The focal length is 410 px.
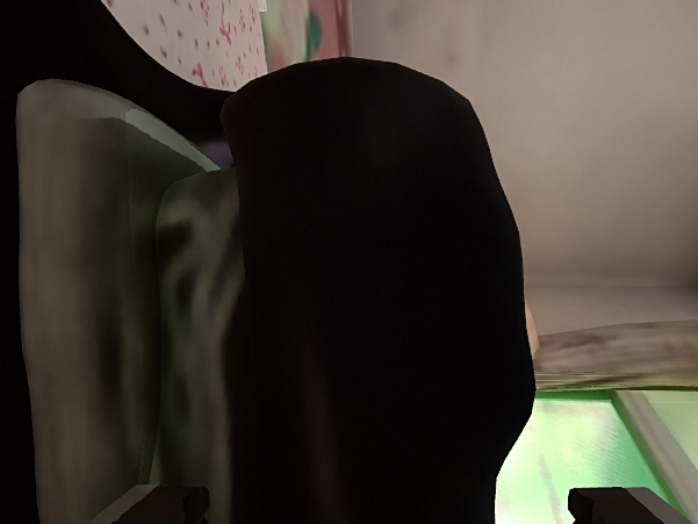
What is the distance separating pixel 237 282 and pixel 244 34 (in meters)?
0.379

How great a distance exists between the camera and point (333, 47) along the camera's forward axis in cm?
157.7

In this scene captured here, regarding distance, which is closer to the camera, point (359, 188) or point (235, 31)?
point (359, 188)

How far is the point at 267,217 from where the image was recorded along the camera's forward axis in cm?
9.2

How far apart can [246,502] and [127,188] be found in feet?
0.331

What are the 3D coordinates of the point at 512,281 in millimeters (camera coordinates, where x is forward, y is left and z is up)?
(82, -34, -5)

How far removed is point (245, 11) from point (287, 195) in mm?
422

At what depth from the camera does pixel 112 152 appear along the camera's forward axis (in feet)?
0.378

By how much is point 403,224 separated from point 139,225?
82 millimetres

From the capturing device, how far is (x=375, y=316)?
0.082 m

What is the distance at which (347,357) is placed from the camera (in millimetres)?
83

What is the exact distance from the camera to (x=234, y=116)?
0.345 ft

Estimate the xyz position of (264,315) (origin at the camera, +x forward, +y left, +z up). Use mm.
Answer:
(91, 18, -12)

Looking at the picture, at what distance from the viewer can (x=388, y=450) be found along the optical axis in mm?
82

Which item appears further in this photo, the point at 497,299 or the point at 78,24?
the point at 78,24

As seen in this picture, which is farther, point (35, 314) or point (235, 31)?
point (235, 31)

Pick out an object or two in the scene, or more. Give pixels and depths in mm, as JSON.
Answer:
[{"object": "folded black sweater", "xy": [383, 489], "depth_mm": 84}, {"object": "folded grey green shirt", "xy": [84, 341], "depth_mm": 115}]

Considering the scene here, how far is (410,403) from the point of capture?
8.0cm
